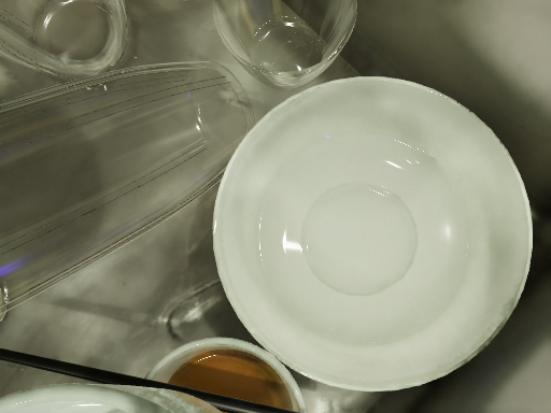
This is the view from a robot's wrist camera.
Not the pixel distance, the real one: how far is the spot at 412,137 from the white bowl at 401,253? (Unit: centimeters) Round it. Number only. -> 7
How much distance separates the camera from the spot at 207,358? (Unit: centimeters) Round it. Number only. -> 33
What's the distance from my viewpoint to the white bowl at 401,253? (Unit: centimeters) Round it. Number only. -> 35
Based on this photo, what's the distance between the spot at 512,252 and the spot at 373,28? (Unit: centimeters) Round it. Number only. -> 15
Give me the range from the camera to the spot at 255,324. (Unit: centimeters) Round it. Number only. -> 32
Is the spot at 419,131 out past 70 centimeters from the camera? -> No.
What's the distance to the spot at 412,137 from the camera position? (Unit: centimeters) Round it. Number only. -> 35
